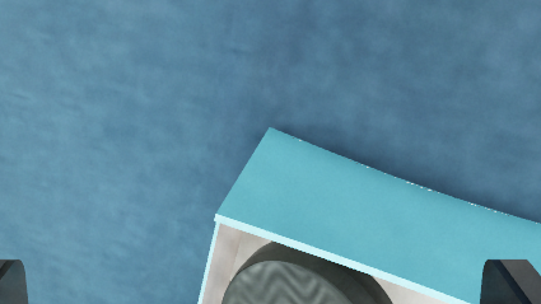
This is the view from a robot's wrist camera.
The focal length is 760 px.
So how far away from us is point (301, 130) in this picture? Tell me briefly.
The depth is 38.0 cm.
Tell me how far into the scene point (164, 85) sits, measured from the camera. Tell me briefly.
Its depth is about 38.9 cm.
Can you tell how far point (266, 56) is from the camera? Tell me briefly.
It's roughly 36.9 cm from the lens.
